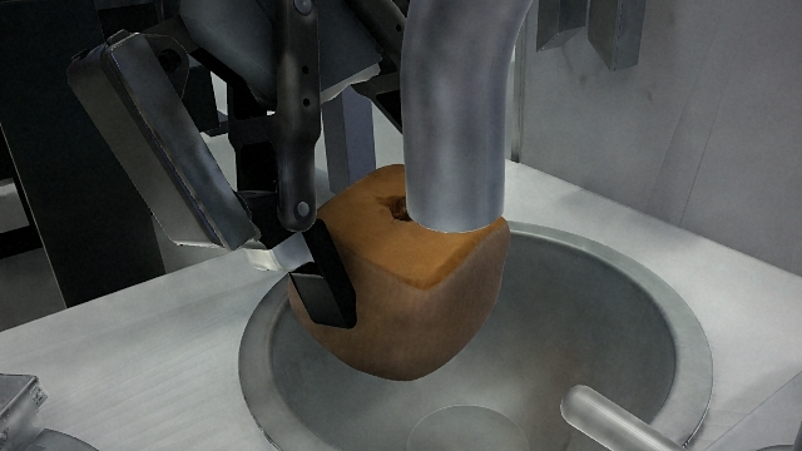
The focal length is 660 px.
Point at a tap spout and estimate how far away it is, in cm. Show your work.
Location: (439, 150)
Endpoints: (401, 104), (506, 118)
Span in pixels = √((506 - 401)² + (118 - 104)²) = 106 px
Physical span ≈ 1.9 cm
Depth = focal length × physical span / span in pixels = 660 × 1.9 / 106 = 11.8 cm
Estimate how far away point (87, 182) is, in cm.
49.6
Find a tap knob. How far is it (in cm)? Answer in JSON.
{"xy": [594, 422], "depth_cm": 11.7}
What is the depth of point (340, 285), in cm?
20.4
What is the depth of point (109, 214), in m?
0.515
